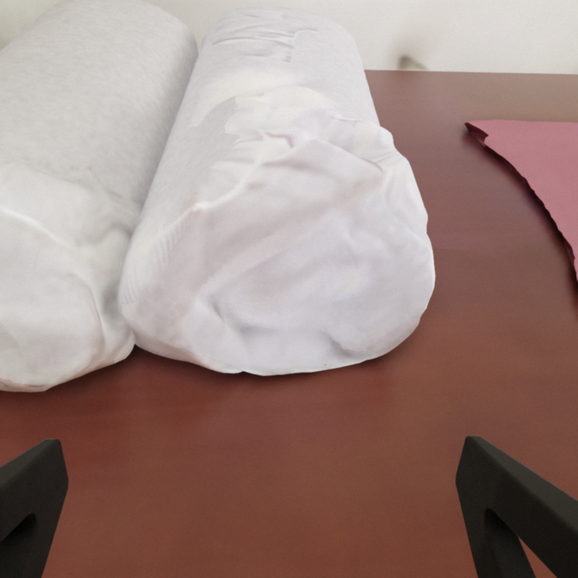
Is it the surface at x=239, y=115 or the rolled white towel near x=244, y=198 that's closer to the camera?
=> The rolled white towel near x=244, y=198
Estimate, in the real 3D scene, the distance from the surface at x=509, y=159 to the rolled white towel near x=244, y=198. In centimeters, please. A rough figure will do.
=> ~31 centimeters
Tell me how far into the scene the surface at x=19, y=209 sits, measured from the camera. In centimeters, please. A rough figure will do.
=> ~17 centimeters
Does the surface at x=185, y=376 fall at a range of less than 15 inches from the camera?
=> Yes
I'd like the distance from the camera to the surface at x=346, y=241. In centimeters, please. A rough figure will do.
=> ~18 centimeters
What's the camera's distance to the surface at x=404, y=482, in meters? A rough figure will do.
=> ~0.20 meters
